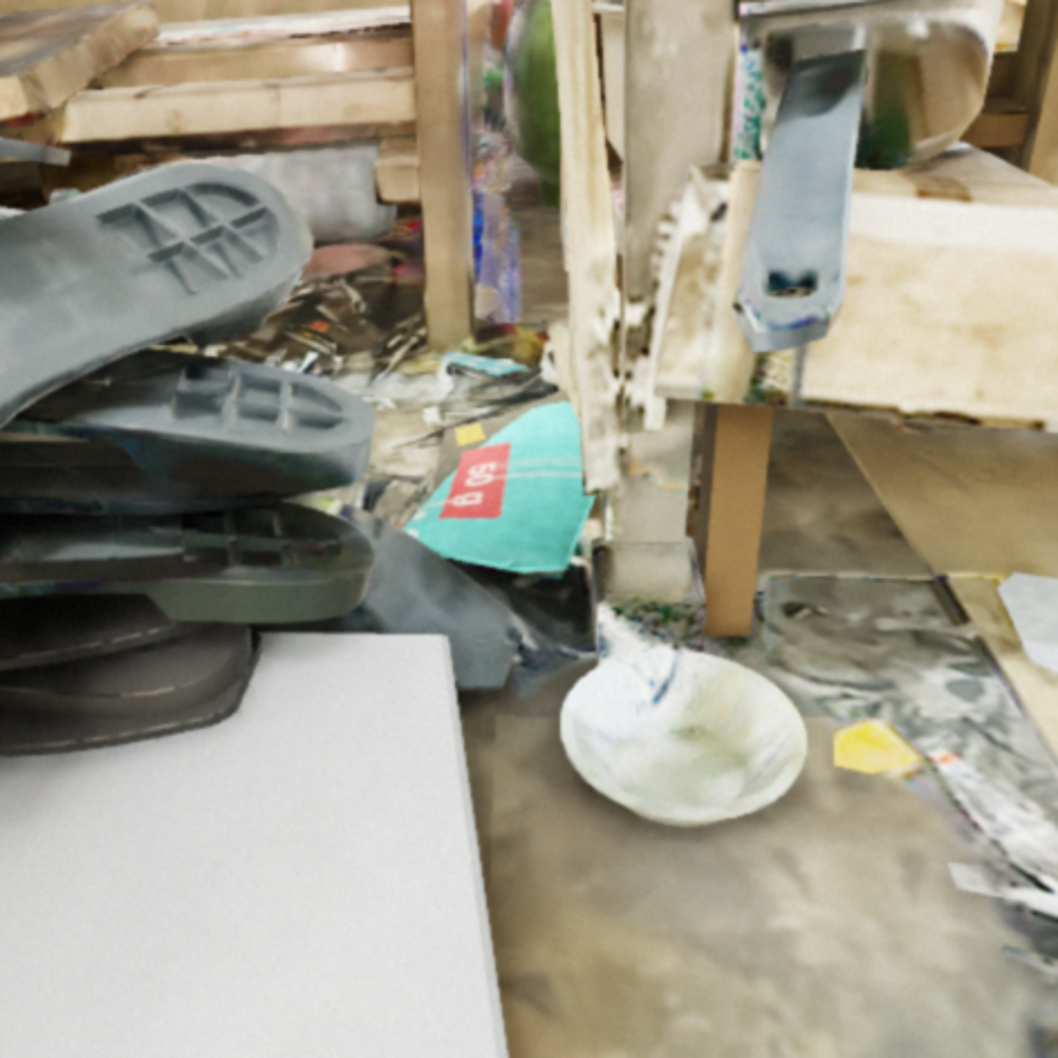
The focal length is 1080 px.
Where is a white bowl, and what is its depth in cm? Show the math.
Pixel: (704, 749)
Endpoints: (560, 738), (806, 738)
Size in pixels = 806 - 560 = 246 px
True size: about 8.3 cm
Depth = focal length * true size / size in pixels = 1080 * 8.3 / 246 = 36.4 cm
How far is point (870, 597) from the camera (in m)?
0.471
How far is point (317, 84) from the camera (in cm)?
70.9
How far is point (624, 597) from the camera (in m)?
0.423
